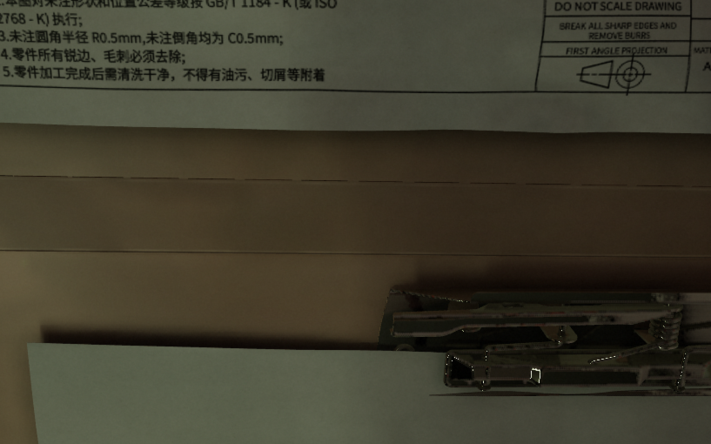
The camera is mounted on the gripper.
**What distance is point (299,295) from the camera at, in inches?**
about 7.1 inches

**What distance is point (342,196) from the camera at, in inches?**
about 6.8 inches

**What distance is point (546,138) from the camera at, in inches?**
about 6.7 inches

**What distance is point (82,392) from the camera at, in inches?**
about 7.1 inches

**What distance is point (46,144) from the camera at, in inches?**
about 6.5 inches

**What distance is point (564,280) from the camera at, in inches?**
about 7.2 inches

